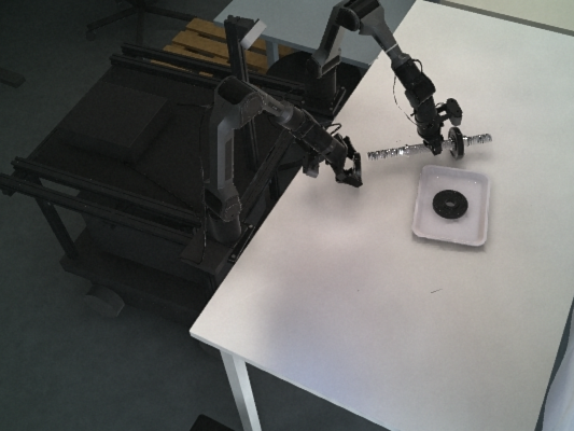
As the crow flies, the dumbbell bar at (406, 151) to the black plate at (459, 209) is twenty-three centimetres.
The black plate at (459, 209) lies at roughly one hundred seventy-one centimetres from the camera.
The range from the camera to the dumbbell bar at (406, 151) is one hundred eighty-one centimetres.
Seen from the camera, point (11, 189) lies at a depth of one hundred ninety centimetres.
distance from point (462, 240) to point (158, 310) is roughly one hundred eighteen centimetres
